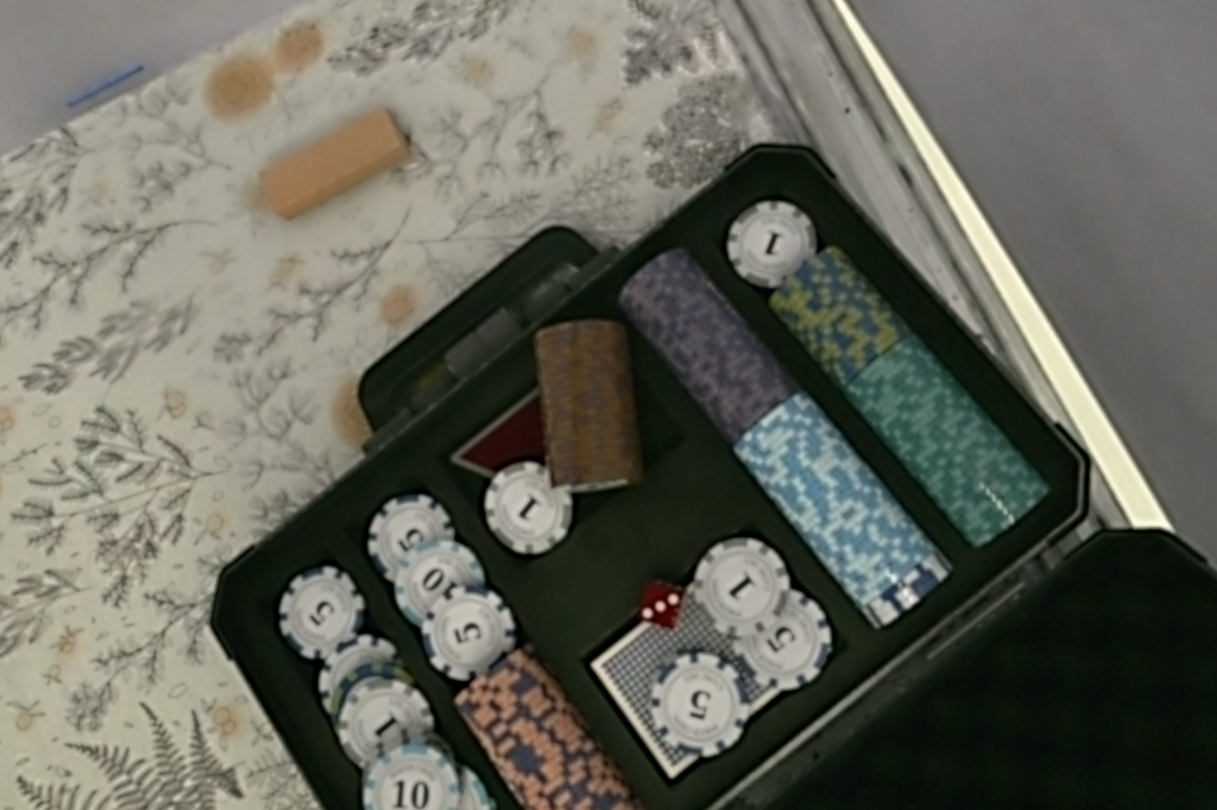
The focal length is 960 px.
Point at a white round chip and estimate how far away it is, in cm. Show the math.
Pixel: (306, 624)
Opposite edges: (297, 578), (341, 644)
Size in pixels = √((341 - 297)² + (644 - 578)²) = 79 px
Physical size ≈ 3.7 cm
Depth = focal length × physical size / size in pixels = 960 × 3.7 / 79 = 45.0 cm
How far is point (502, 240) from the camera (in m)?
0.491
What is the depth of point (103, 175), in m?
0.532
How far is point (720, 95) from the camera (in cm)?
48.9
